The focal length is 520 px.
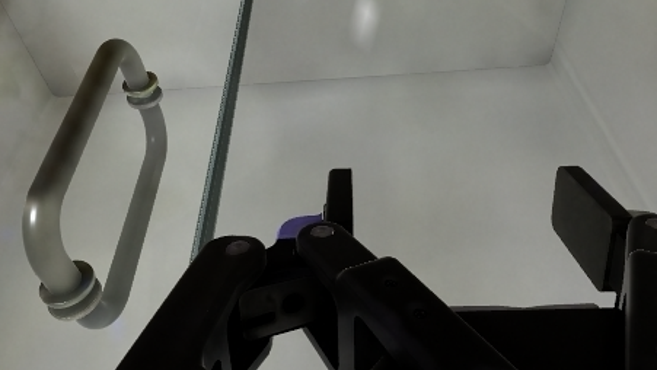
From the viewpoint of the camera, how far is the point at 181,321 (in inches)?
3.77

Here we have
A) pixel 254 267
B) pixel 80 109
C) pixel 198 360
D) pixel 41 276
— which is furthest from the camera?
pixel 80 109

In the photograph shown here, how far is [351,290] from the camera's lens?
0.316 feet

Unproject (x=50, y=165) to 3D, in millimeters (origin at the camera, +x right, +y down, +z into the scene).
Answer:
(-166, -13, 329)

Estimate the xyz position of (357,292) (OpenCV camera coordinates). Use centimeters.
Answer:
(0.5, 1.9, 9.4)

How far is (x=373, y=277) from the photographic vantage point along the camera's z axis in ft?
0.32

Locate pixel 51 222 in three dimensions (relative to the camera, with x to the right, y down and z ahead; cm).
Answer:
(-15.7, 2.0, 31.5)

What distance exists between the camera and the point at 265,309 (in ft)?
0.39

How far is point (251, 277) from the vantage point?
0.11m

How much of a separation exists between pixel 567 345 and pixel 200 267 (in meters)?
0.07

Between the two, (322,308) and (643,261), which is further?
(322,308)

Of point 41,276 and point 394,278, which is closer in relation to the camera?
point 394,278

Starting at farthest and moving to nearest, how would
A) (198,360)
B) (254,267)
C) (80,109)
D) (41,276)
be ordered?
(80,109) → (41,276) → (254,267) → (198,360)

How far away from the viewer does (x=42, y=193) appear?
316 mm

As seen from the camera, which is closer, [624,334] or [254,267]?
[624,334]

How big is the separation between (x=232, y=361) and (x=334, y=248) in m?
0.03

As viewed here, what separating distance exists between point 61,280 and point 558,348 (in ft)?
1.02

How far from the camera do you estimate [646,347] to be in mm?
77

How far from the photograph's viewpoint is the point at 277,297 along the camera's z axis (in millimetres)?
118

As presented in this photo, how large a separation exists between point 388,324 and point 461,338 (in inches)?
0.46

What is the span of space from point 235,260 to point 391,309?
3.9cm

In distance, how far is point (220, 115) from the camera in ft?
1.47
